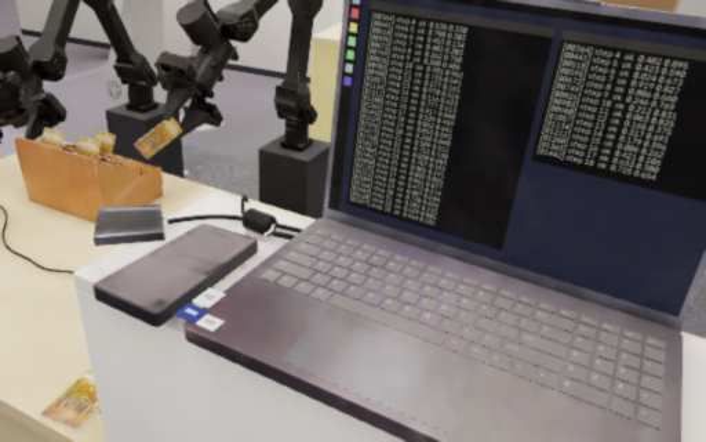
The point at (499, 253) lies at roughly 54.6 centimeters from the camera.
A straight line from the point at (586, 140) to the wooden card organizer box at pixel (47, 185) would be 98.0 centimeters long.
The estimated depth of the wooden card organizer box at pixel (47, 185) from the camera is 109.0 centimeters.
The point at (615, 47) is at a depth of 45.0 centimeters.
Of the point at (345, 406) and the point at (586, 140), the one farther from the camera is the point at (586, 140).
